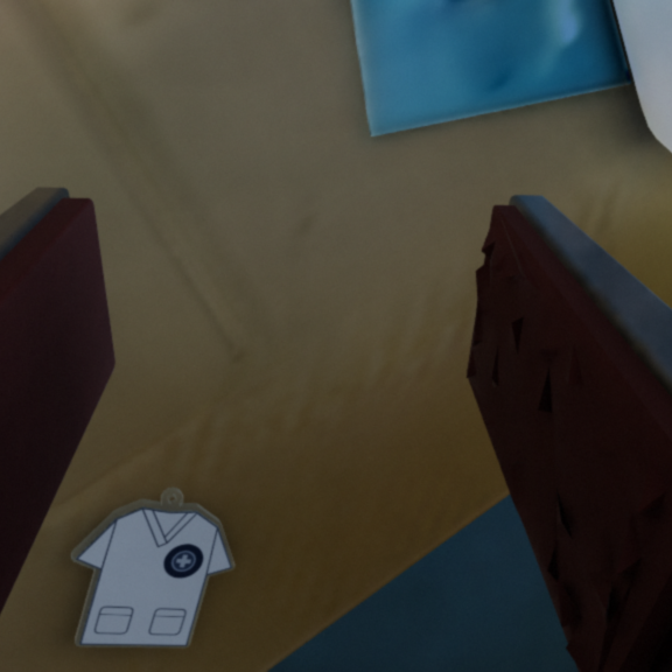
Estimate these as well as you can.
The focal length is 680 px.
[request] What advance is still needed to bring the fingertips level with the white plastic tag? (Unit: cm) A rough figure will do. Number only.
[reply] 8
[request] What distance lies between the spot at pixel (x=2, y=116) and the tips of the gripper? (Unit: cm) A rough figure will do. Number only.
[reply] 12
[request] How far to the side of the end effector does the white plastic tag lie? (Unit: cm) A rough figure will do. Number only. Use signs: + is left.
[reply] 4
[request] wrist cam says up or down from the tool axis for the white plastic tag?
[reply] down
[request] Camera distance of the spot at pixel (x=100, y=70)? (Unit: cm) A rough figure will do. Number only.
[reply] 16
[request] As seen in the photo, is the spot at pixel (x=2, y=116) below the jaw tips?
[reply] no
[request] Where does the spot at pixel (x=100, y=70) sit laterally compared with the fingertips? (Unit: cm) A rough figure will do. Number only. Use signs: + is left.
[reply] 5
